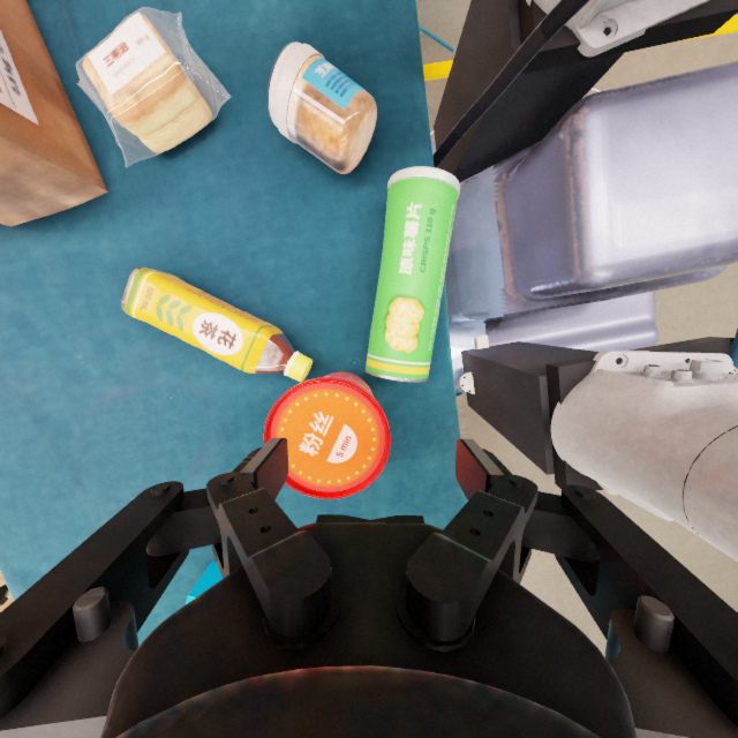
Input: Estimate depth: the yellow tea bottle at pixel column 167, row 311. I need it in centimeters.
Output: 30.5
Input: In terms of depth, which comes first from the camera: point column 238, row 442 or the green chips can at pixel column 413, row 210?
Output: green chips can at pixel column 413, row 210
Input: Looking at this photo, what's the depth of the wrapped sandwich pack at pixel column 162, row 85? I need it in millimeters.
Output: 270
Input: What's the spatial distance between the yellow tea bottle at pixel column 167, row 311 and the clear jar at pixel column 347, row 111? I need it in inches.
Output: 10.5
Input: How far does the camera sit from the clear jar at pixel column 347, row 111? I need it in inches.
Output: 10.1
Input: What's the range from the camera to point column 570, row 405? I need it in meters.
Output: 0.337
